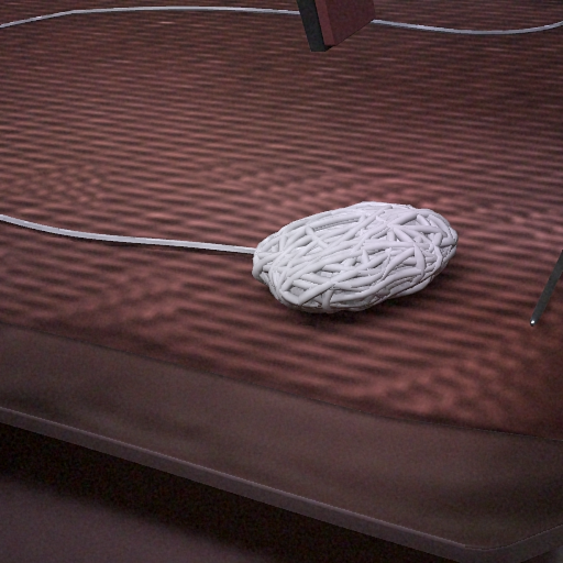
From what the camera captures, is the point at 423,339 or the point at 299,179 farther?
the point at 299,179

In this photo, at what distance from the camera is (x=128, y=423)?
0.738 feet

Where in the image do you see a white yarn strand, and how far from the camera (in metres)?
(59, 232), 0.300 metres

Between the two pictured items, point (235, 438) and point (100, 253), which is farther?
point (100, 253)

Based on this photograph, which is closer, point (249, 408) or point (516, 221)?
point (249, 408)

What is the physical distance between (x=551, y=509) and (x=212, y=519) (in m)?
0.090

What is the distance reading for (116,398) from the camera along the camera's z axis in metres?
0.233

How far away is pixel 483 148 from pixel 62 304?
5.94 inches

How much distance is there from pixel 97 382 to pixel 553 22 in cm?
29.0

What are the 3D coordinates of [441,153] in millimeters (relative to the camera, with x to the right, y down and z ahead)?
(54, -43, 334)

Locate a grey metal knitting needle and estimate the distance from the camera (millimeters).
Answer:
(552, 284), 256 millimeters

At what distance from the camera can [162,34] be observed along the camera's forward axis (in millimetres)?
459

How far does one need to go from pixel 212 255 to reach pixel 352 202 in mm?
50

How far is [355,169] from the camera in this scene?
328mm

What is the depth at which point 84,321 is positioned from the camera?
0.864ft

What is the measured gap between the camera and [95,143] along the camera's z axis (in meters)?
0.360

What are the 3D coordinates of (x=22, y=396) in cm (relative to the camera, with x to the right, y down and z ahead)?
(-6.1, 2.7, 23.6)

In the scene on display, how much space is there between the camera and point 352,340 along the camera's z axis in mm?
248

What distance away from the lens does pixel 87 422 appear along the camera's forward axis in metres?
0.226

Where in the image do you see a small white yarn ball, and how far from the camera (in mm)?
(406, 257), 248 mm
